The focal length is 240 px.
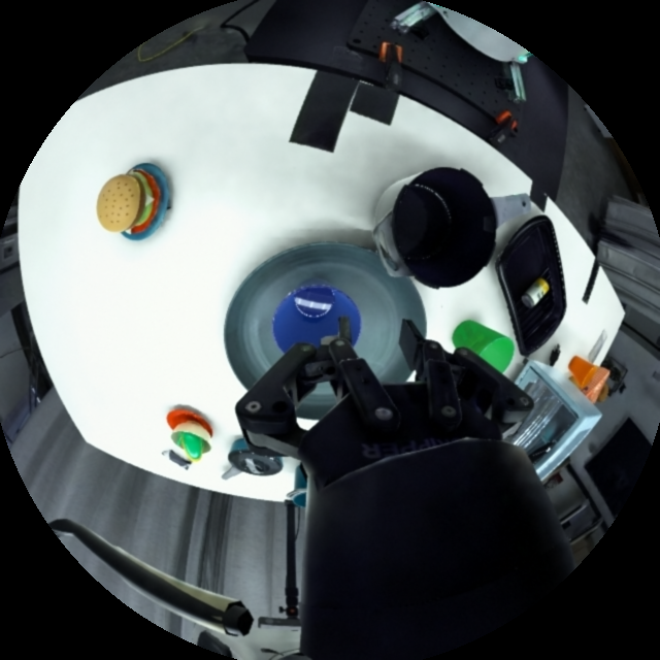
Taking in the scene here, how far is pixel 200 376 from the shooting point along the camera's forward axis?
12.83 inches

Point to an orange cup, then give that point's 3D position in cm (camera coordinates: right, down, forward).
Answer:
(578, 366), at (68.8, 10.2, 38.8)

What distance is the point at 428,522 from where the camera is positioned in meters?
0.030

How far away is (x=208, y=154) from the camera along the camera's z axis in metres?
0.188

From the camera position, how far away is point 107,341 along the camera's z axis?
280 millimetres

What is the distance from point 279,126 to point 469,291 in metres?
0.324

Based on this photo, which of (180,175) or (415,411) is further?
(180,175)

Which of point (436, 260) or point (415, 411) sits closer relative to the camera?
point (415, 411)

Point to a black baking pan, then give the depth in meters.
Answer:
(536,325), 0.340 meters

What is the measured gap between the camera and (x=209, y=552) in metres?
0.575

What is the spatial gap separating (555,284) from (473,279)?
0.689 feet

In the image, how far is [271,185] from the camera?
0.712 ft

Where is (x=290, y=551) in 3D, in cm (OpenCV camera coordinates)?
(-10.8, 60.0, 43.4)

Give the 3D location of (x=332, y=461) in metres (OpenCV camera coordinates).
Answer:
(0.001, 0.041, 0.067)

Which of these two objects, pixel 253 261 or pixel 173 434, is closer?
pixel 253 261

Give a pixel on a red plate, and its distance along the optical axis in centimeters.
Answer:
[179, 415], 36.0 centimeters

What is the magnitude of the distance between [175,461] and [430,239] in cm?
69.6

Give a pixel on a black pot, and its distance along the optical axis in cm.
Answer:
[455, 205], 22.4 cm

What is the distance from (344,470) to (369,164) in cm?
27.4

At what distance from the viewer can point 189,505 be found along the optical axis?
727 mm

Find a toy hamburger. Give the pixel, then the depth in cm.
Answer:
[124, 210], 15.2 cm

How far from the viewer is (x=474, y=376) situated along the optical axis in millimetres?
118
